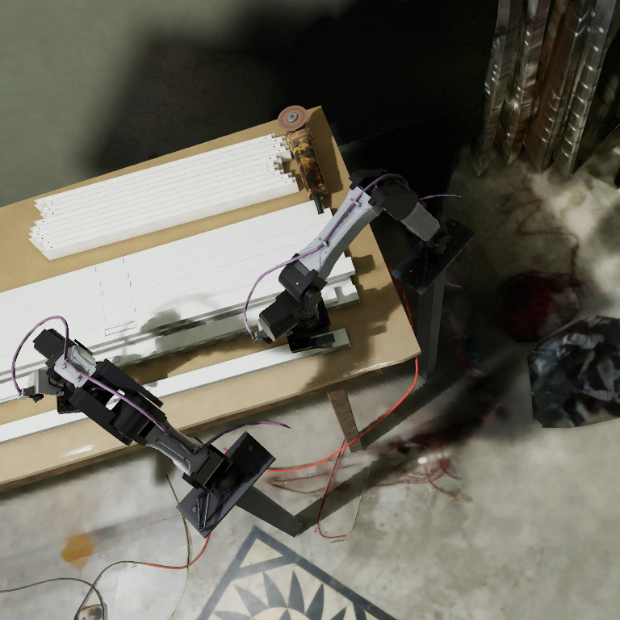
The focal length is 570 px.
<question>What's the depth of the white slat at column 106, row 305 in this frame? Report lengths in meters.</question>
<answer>Approximately 1.52 m.</answer>
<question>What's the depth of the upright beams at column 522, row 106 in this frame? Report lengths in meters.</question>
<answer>Approximately 2.29 m.</answer>
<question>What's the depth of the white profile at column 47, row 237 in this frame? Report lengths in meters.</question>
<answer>Approximately 1.63 m.</answer>
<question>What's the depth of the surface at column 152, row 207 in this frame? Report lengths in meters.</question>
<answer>Approximately 1.62 m.</answer>
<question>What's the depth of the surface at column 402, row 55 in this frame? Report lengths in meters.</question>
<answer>Approximately 2.42 m.</answer>
